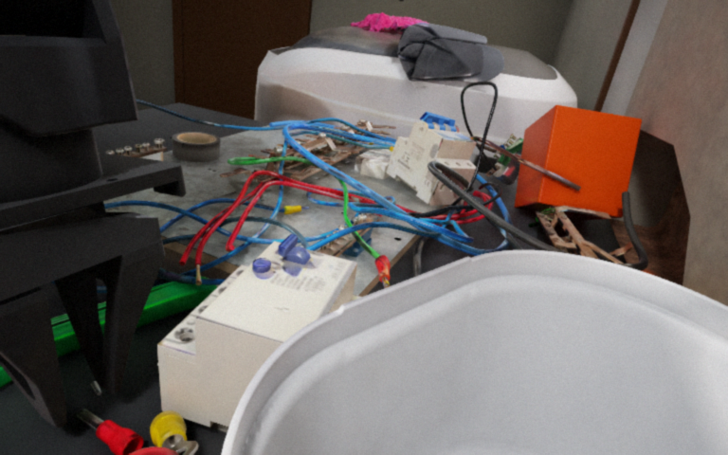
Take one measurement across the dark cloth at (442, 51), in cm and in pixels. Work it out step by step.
Physical span ≈ 16.5 cm
Edges: (397, 51), (501, 53)
Apparent span = √((501 − 397)² + (53 − 51)²) = 104 px
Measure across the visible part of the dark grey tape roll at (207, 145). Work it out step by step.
Physical span ≈ 5.1 cm
Edges: (172, 146), (220, 146)
Apparent span = 220 − 172 = 48 px
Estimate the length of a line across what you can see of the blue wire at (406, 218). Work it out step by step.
Physical span ≈ 8.6 cm
Edges: (347, 205), (464, 232)
Apparent span = √((464 − 347)² + (232 − 205)²) = 120 px
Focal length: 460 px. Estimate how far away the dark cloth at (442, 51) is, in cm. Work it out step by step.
Distance = focal length × physical span / apparent span = 460 × 16.5 / 104 = 73.0 cm
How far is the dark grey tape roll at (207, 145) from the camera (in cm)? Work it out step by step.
Distance = focal length × physical span / apparent span = 460 × 5.1 / 48 = 48.9 cm
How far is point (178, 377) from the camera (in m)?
0.203
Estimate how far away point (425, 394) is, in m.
0.183
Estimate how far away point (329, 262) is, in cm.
24.0
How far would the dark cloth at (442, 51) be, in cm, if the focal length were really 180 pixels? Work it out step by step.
Distance = focal length × physical span / apparent span = 180 × 16.5 / 104 = 28.6 cm
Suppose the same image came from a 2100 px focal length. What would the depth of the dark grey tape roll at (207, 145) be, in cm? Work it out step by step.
Distance = focal length × physical span / apparent span = 2100 × 5.1 / 48 = 223.1 cm
